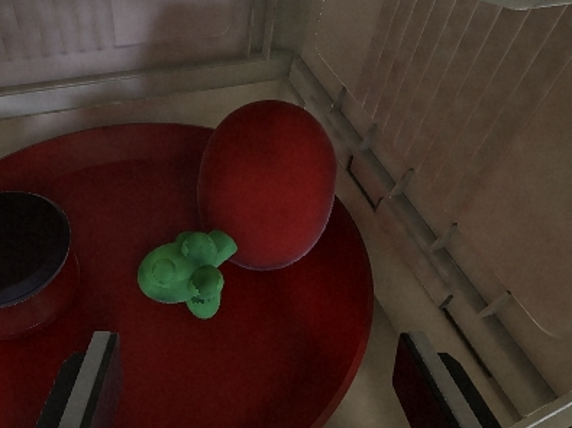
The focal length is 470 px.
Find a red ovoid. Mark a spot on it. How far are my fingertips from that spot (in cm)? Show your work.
Where the fingertips would meet: at (255, 328), depth ≈ 15.9 cm
Red ovoid: at (290, 185), depth ≈ 21.6 cm
Forward = object depth - fingertip depth = 21.6 - 15.9 = 5.7 cm
Right of the fingertips ≈ 2.0 cm
Down from the fingertips ≈ -4.7 cm
Total distance = √(forward² + right² + down²) = √(5.7² + 2.0² + (-4.7)²) = 7.7 cm
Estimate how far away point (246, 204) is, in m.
0.221
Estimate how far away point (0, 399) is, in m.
0.225
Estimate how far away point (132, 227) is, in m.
0.298
